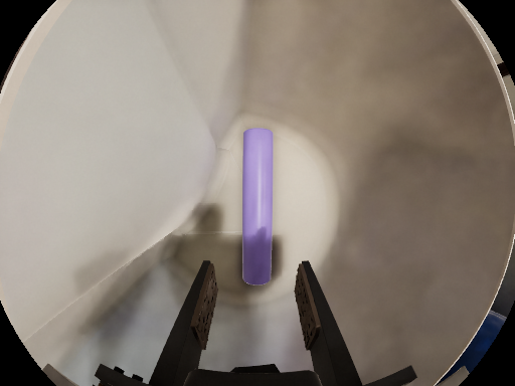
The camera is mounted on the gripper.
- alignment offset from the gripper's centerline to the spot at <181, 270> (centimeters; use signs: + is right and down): -9, 7
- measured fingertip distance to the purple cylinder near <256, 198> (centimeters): 10
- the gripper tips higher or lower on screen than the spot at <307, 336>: higher
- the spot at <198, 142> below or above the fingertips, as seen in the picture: above
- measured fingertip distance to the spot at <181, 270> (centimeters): 14
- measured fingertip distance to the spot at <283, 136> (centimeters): 15
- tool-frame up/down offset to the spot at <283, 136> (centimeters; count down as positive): -8
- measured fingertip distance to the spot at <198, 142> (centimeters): 9
